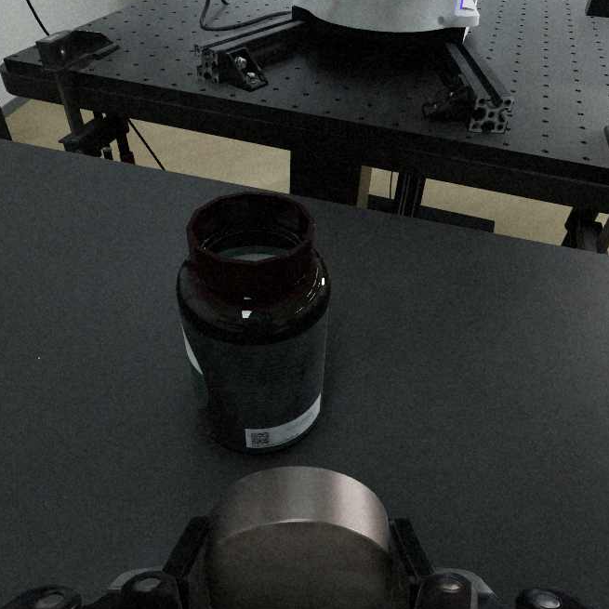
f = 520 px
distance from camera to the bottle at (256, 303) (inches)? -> 7.6 in
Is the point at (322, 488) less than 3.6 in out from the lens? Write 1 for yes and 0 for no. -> 0
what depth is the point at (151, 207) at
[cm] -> 40.8 cm
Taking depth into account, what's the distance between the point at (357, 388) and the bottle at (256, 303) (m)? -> 0.112 m
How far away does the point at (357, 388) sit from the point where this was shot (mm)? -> 284 mm
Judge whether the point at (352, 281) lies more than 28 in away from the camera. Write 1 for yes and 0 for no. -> 0
